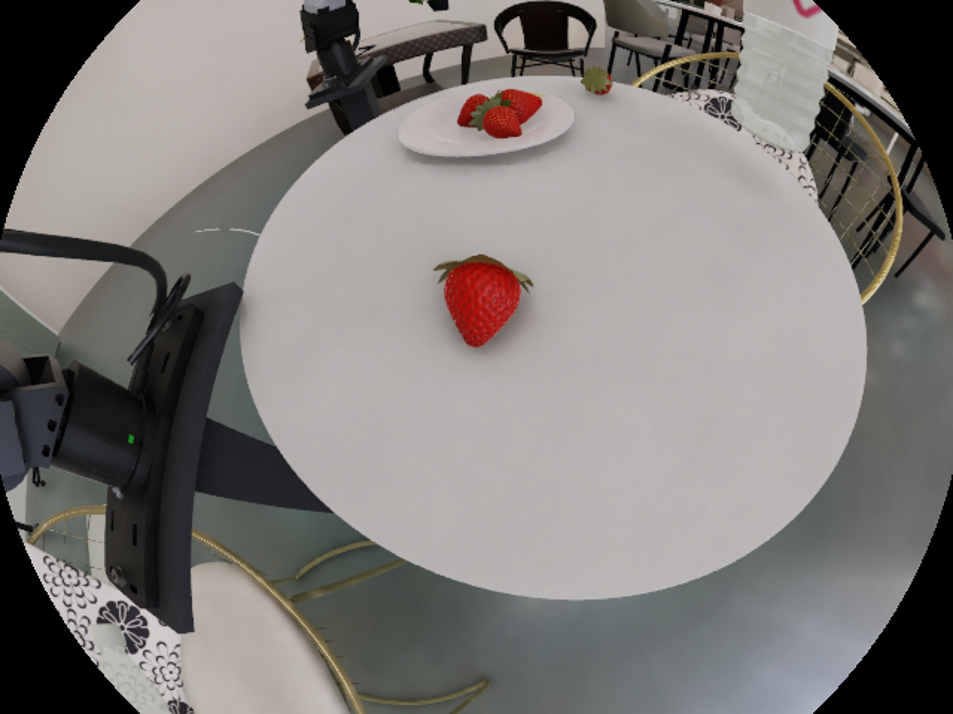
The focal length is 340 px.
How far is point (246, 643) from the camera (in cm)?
23.3
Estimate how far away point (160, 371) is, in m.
0.149
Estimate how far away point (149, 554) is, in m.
0.099
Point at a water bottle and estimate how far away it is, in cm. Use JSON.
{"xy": [770, 121], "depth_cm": 12.7}
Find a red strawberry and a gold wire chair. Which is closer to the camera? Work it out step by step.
Red strawberry: at (480, 284), depth ≈ 13.4 cm
Gold wire chair: at (353, 695), depth ≈ 22.7 cm
Compare the depths: 13.4 < 22.7
Answer: red strawberry
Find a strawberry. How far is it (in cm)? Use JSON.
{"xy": [487, 116], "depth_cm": 21.6}
